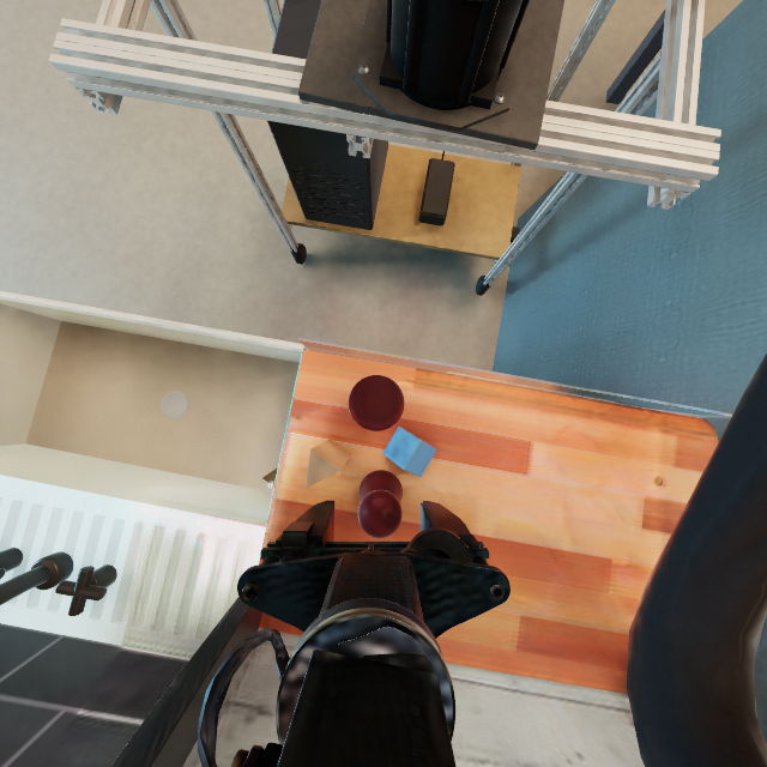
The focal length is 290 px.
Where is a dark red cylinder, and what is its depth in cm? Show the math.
Location: (385, 406)
Edge pixels: (356, 383), (396, 422)
Size in pixels = sqrt((396 - 356)^2 + (422 - 383)^2) = 56 px
Actual size ≈ 4.0 cm
Distance from the camera = focal length * actual size / size in pixels = 290 * 4.0 / 56 = 20.7 cm
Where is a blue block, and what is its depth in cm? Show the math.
Location: (399, 448)
Edge pixels: (390, 441), (429, 464)
Size in pixels = sqrt((429 - 390)^2 + (464 - 441)^2) = 45 px
Actual size ≈ 4.1 cm
Distance from the camera = focal length * actual size / size in pixels = 290 * 4.1 / 45 = 26.4 cm
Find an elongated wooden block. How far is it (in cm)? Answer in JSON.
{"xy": [334, 459], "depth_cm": 20.6}
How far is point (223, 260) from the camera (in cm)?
84.2
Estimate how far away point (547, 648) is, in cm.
25.0
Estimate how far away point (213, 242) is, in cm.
84.7
